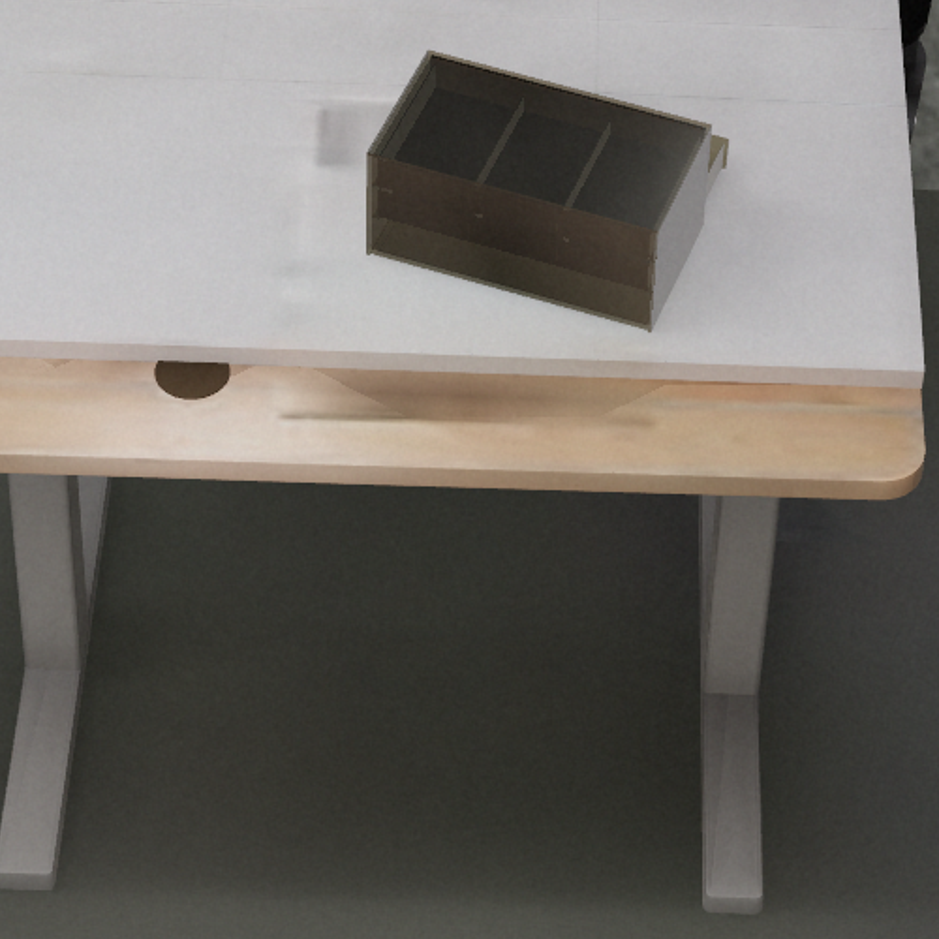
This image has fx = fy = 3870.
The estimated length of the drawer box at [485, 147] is 0.26 m.
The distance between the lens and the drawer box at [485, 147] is 2.88 m.
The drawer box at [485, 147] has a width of 0.16 m.
